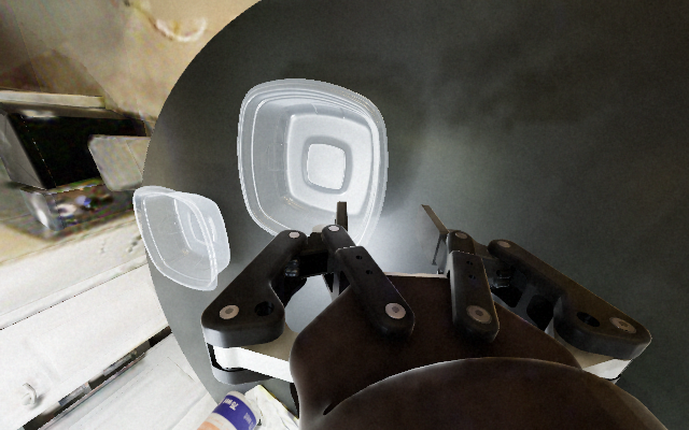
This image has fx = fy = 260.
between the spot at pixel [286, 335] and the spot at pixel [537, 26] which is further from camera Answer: The spot at pixel [537, 26], by depth.
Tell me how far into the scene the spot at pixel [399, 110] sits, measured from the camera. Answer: I'd estimate 264 millimetres.
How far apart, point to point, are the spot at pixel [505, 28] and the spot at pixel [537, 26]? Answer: Roughly 22 millimetres.
